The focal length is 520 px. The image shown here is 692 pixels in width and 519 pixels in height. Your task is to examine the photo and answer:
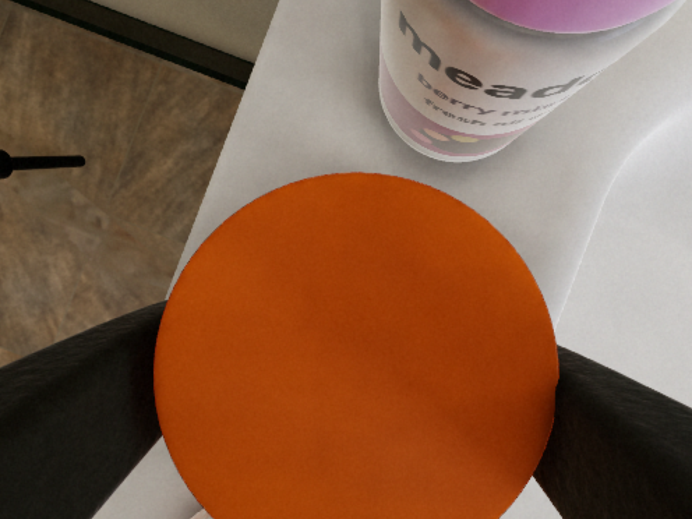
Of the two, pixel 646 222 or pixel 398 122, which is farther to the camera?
pixel 646 222

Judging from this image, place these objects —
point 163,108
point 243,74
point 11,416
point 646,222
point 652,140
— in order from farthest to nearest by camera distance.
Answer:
point 163,108
point 243,74
point 646,222
point 652,140
point 11,416

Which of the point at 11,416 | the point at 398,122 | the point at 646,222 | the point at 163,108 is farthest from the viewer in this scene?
the point at 163,108

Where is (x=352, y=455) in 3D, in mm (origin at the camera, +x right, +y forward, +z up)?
(1, 75, -28)

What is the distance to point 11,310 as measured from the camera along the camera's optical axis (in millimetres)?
1023

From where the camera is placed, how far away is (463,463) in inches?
2.92

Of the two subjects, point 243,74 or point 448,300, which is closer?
point 448,300

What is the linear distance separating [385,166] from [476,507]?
3.24 inches

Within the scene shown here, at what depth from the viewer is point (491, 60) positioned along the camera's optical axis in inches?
2.39

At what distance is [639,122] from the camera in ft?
0.423

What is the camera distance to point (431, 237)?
0.241ft

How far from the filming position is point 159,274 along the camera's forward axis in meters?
1.006

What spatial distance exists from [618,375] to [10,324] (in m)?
1.169

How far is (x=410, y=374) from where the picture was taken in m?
0.074

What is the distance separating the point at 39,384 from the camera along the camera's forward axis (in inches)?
2.59

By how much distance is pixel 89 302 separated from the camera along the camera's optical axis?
1.015 meters

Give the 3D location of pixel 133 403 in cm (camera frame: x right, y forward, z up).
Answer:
(-3.1, 8.0, -2.1)

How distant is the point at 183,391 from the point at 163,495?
7.8 cm

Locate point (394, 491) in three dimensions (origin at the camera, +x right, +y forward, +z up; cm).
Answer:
(0.7, 7.5, -3.3)

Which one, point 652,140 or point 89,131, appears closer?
point 652,140

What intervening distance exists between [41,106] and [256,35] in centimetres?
55.8

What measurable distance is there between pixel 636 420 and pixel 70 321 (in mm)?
1110

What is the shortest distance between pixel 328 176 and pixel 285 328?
0.023 meters
